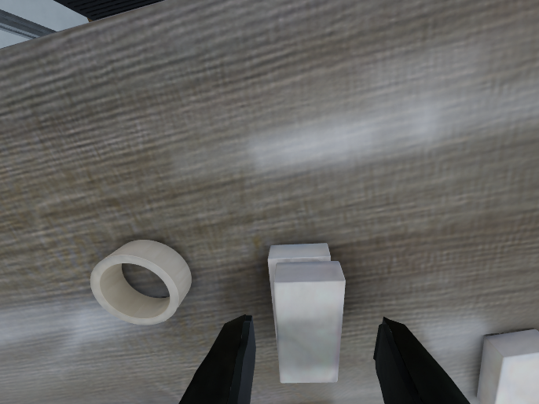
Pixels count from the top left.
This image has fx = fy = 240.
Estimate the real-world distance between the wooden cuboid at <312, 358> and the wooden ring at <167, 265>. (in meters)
0.080 meters or so.
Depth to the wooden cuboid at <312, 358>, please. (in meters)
0.109 meters or so.
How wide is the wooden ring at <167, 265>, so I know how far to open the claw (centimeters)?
Just about 3.9 centimeters.
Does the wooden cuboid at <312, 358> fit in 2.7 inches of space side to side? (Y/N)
Y
